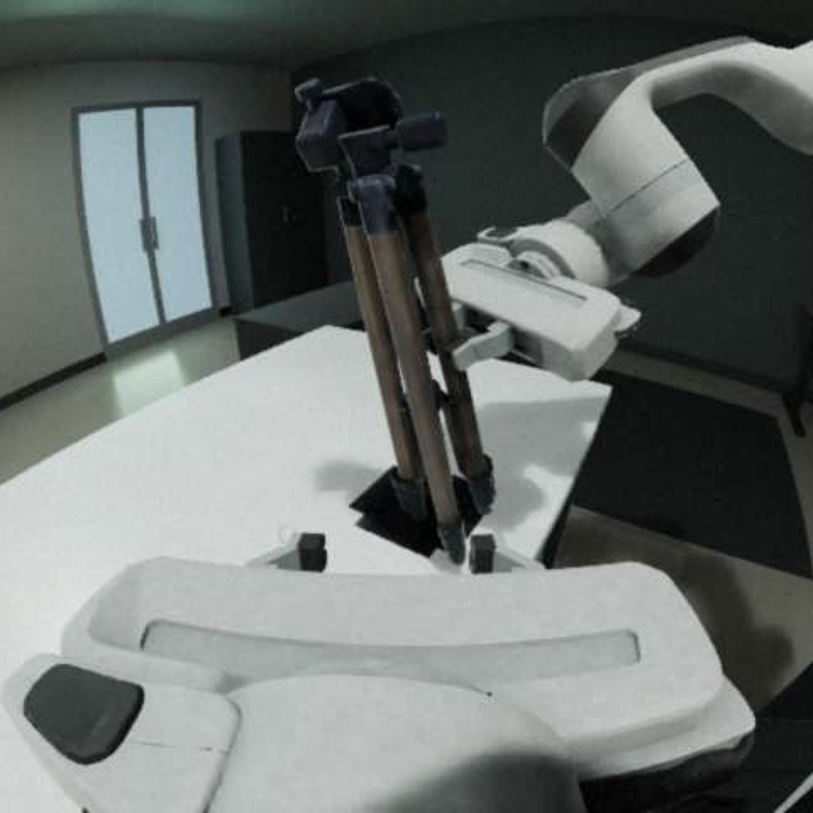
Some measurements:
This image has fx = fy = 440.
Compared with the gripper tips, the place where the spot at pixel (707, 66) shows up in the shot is higher.
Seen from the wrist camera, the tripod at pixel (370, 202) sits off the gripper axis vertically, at 170 mm up.
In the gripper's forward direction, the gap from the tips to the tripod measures 65 mm.
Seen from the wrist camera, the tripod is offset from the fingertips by 17 mm to the left.
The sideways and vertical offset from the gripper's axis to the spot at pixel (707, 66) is 258 mm to the right and 342 mm up.
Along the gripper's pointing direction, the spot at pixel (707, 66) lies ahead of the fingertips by 106 mm.
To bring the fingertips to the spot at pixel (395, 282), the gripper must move 4 mm to the left, 126 mm up and 86 mm forward.
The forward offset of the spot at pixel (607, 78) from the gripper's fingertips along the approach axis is 119 mm.
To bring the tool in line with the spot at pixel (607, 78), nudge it right.
